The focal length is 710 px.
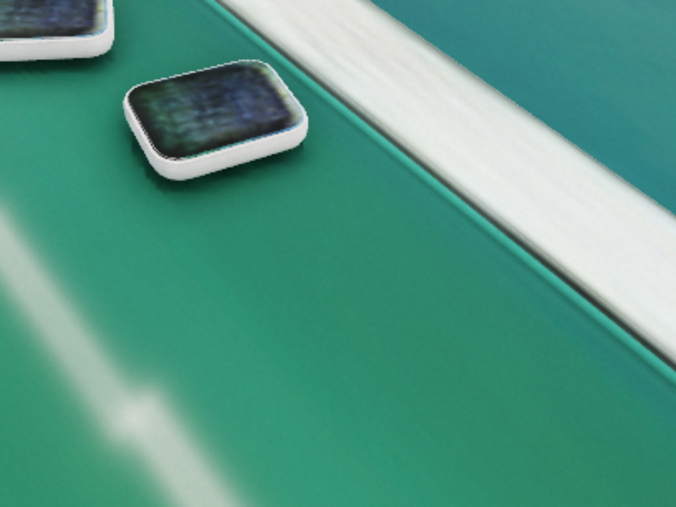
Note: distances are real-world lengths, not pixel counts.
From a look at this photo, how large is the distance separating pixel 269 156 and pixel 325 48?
55mm

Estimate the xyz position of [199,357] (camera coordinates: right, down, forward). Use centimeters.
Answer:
(-3.2, 2.4, 16.8)

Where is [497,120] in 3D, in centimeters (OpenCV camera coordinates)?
(5.2, -4.3, 23.0)

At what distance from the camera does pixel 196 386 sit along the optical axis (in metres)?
0.16

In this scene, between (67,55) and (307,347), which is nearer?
(307,347)

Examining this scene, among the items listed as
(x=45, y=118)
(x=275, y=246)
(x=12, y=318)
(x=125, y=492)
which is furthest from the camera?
(x=45, y=118)

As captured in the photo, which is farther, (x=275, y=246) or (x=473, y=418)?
(x=275, y=246)

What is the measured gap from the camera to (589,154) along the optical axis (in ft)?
0.74

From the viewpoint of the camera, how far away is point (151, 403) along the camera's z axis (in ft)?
0.52

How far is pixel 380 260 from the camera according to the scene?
0.629 ft

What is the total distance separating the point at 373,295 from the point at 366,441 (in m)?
0.04

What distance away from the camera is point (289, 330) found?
175 millimetres

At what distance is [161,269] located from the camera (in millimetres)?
183

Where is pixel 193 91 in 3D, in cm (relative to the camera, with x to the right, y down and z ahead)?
(-4.3, -4.8, 21.1)

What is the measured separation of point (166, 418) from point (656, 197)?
0.16 meters

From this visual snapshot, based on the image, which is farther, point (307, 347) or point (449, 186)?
point (449, 186)

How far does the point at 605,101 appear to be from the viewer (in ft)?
0.80

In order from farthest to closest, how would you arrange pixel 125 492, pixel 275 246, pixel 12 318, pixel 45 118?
pixel 45 118 > pixel 275 246 > pixel 12 318 > pixel 125 492

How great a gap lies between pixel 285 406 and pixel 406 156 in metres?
0.09

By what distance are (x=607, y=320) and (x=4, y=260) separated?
0.15 meters

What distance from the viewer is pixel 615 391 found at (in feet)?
0.57

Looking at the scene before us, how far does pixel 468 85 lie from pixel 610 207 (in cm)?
6.5

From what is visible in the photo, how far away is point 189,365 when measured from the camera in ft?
0.55
